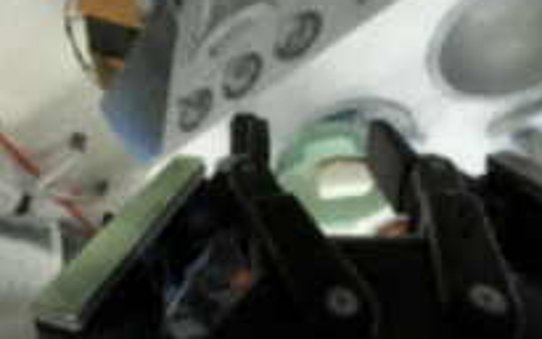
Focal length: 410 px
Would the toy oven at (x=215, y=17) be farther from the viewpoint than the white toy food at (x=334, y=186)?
Yep.
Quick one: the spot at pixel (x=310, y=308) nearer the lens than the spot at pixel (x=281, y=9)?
Yep.
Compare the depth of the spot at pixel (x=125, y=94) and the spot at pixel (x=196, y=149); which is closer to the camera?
The spot at pixel (x=196, y=149).
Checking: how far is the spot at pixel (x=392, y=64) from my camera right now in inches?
14.2 inches.
